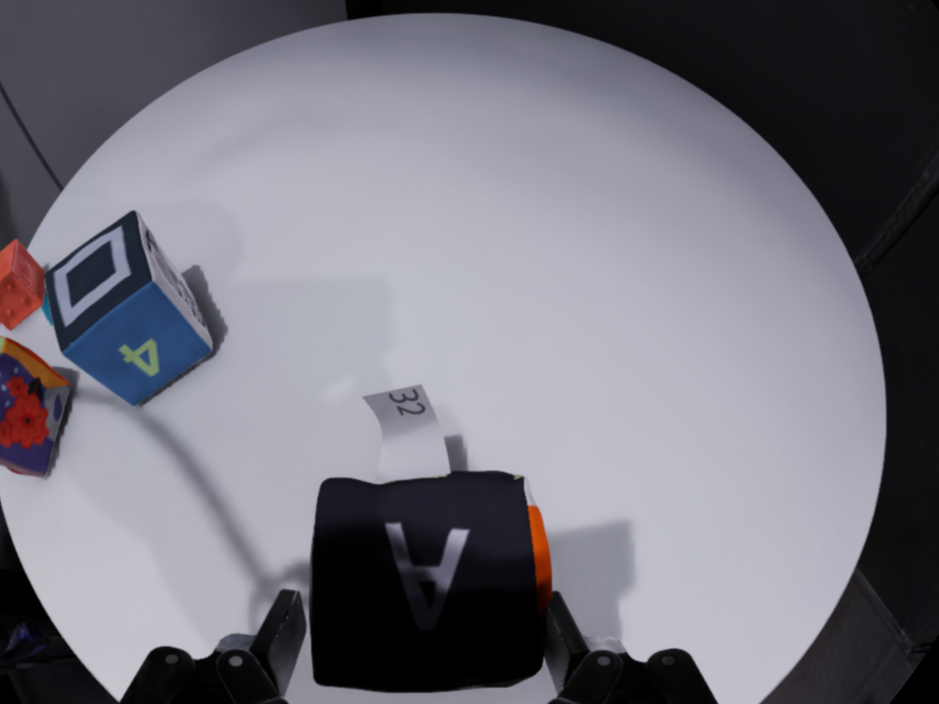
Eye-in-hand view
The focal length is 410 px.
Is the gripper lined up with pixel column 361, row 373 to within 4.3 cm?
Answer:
no
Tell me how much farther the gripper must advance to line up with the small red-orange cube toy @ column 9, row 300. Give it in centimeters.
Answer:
~11 cm
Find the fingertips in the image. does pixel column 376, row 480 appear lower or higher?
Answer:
higher
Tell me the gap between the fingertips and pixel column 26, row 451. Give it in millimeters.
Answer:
~271 mm
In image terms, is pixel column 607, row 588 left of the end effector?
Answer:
no
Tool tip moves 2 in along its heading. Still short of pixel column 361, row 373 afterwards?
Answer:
yes
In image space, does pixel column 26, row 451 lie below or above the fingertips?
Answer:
above
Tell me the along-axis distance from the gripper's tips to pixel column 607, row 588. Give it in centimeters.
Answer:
~3 cm
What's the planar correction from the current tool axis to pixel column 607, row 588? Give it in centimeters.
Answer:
right by 10 cm; down by 4 cm
